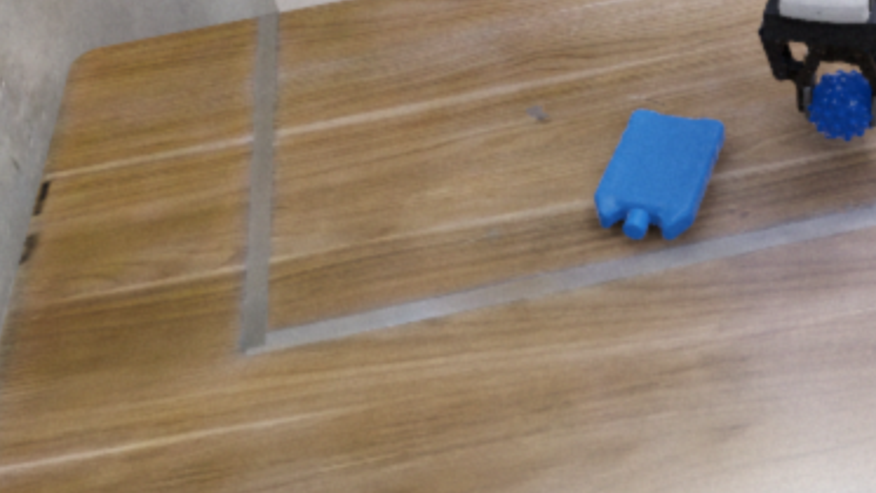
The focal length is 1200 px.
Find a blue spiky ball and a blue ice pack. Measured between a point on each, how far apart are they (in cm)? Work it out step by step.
Blue spiky ball: at (848, 120), depth ≈ 101.4 cm
Blue ice pack: at (677, 165), depth ≈ 104.2 cm
Difference in the image plane ≈ 14.7 cm
Depth difference = 104.2 - 101.4 = 2.8 cm
Straight-line distance = √(difference in the image plane² + depth difference²) = √(14.7² + 2.8²) = 15.0 cm
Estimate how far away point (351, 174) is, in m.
1.131
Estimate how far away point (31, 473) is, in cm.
93.9
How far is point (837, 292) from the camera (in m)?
0.949
